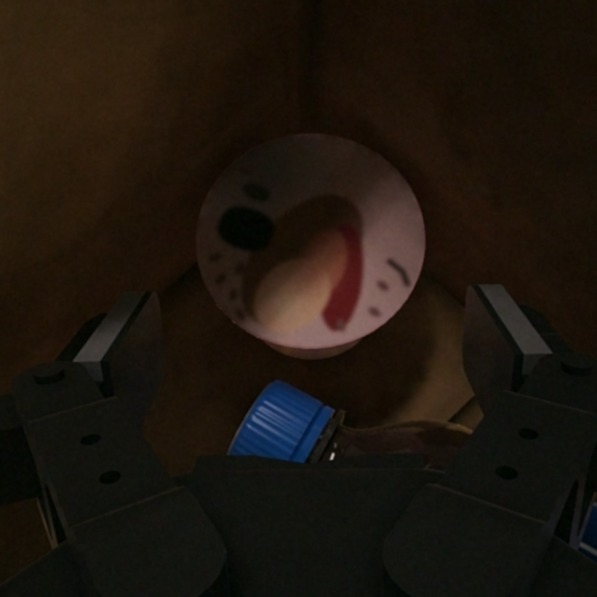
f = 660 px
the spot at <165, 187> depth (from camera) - 7 inches
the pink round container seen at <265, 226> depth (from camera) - 7 inches
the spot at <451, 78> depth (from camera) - 5 inches
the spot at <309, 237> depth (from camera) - 7 inches
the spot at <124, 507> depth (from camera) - 3 inches
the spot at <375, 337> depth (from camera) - 9 inches
